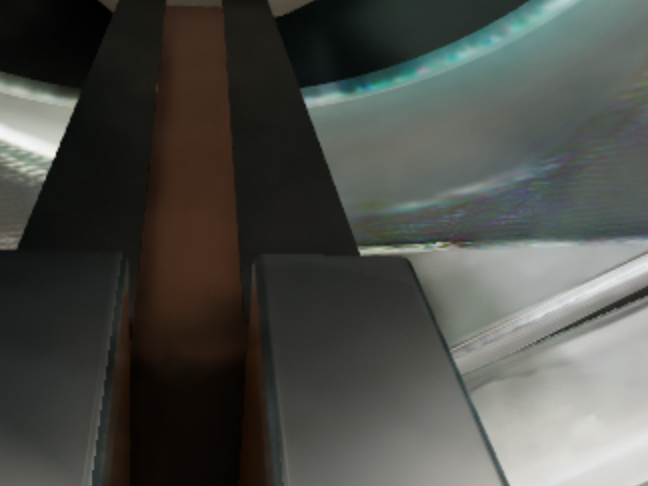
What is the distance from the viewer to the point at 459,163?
0.320 ft

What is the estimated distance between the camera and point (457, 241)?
11.8cm

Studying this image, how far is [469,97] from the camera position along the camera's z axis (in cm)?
8.5

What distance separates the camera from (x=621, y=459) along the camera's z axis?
0.670 m

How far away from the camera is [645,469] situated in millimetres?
682

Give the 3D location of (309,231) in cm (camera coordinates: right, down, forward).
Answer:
(-0.1, -0.1, 4.7)

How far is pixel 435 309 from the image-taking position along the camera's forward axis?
0.691 metres

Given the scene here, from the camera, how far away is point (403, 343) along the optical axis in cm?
3.2

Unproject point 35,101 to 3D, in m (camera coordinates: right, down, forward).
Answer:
(-0.027, -0.013, 0.083)

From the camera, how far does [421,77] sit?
0.080 meters

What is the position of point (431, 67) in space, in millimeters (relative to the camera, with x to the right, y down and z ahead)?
(9, -15, 78)

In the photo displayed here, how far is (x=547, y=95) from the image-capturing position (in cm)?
8.5
